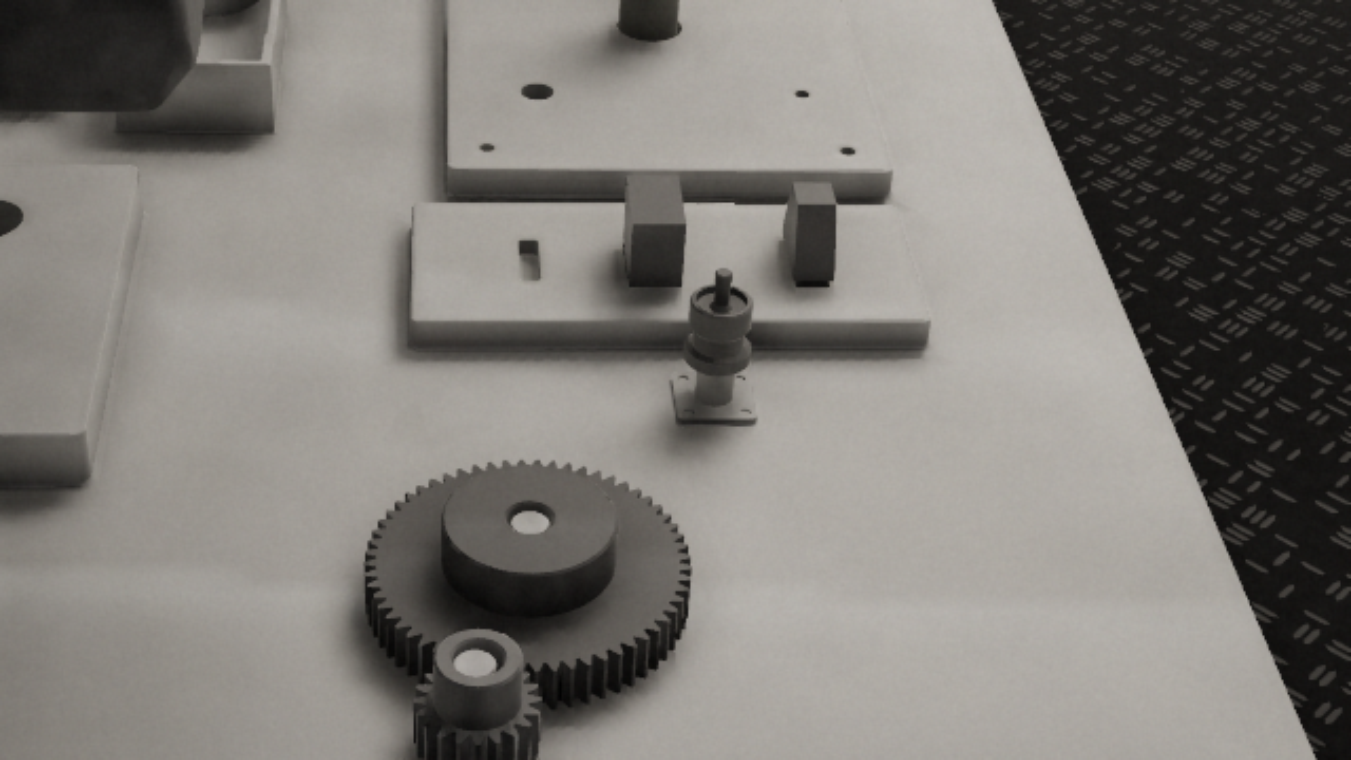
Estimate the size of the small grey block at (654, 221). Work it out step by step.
True size ≈ 2.6 cm
Edge pixels: (654, 175), (654, 286)
Apparent size = 286 - 175 = 111 px
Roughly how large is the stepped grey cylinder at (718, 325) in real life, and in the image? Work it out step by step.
True size ≈ 2.3 cm
Edge pixels: (716, 375), (721, 268)
Apparent size = √((721 - 716)² + (375 - 268)²) = 107 px
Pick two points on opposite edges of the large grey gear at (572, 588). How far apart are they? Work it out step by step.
True size ≈ 6.3 cm
Edge pixels: (367, 546), (688, 613)
Apparent size = √((688 - 367)² + (613 - 546)²) = 328 px
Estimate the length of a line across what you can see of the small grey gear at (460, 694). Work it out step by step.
True size ≈ 2.2 cm
Edge pixels: (416, 694), (538, 694)
Apparent size = 538 - 416 = 122 px
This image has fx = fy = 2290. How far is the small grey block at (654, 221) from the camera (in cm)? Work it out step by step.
Distance = focal length × true size / apparent size = 2290 × 2.6 / 111 = 53.6 cm
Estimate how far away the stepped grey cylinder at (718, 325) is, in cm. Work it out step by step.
Distance = focal length × true size / apparent size = 2290 × 2.3 / 107 = 49.2 cm
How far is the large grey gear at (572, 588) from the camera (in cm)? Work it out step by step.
Distance = focal length × true size / apparent size = 2290 × 6.3 / 328 = 44.0 cm
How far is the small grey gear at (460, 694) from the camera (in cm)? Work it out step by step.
Distance = focal length × true size / apparent size = 2290 × 2.2 / 122 = 41.3 cm
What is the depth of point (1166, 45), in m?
0.67
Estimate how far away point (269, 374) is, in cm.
49.9
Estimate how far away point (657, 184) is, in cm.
52.4
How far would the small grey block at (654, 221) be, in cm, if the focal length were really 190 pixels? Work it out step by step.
Distance = focal length × true size / apparent size = 190 × 2.6 / 111 = 4.5 cm
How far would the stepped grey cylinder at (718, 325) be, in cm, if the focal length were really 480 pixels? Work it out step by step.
Distance = focal length × true size / apparent size = 480 × 2.3 / 107 = 10.3 cm
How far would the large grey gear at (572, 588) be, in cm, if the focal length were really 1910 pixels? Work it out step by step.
Distance = focal length × true size / apparent size = 1910 × 6.3 / 328 = 36.7 cm
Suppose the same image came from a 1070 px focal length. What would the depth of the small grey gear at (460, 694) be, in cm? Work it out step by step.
Distance = focal length × true size / apparent size = 1070 × 2.2 / 122 = 19.3 cm
